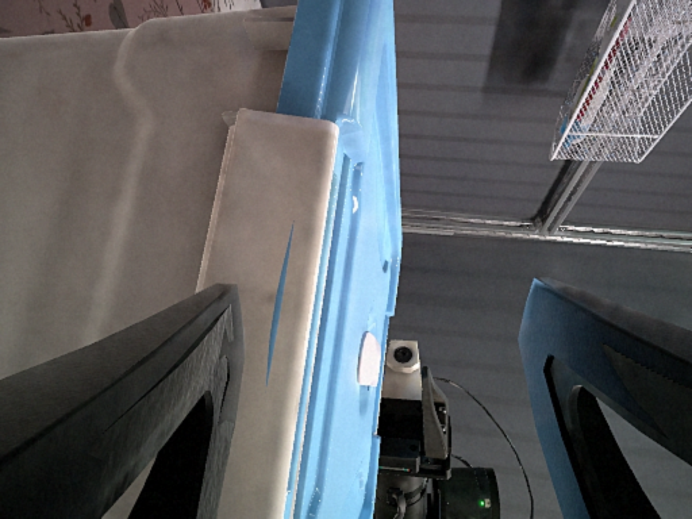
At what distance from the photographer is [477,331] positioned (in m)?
0.94

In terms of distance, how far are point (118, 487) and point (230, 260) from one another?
2.72 inches

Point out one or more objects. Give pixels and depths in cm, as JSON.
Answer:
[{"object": "blue plastic bin lid", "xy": [348, 89], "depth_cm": 12.2}, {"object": "white mesh basket", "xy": [615, 33], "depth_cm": 42.3}]

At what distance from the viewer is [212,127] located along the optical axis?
0.14m

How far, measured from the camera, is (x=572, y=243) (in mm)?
1002

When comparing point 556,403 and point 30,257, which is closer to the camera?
point 556,403

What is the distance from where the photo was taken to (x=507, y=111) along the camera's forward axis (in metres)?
0.72

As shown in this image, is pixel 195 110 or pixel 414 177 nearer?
pixel 195 110

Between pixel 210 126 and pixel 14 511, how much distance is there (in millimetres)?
124

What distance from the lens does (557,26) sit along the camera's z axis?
0.58 m

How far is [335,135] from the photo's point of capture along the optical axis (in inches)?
4.66

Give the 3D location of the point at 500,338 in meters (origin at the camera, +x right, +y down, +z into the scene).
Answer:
(0.291, 0.149, 0.933)

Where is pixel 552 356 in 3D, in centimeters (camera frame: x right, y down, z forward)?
(3.2, 1.5, 7.8)

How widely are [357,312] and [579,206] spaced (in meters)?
0.86

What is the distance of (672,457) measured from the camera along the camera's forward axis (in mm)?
824

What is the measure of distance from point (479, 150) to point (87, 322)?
766 mm

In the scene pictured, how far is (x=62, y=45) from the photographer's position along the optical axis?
163mm

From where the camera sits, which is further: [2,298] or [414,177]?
[414,177]
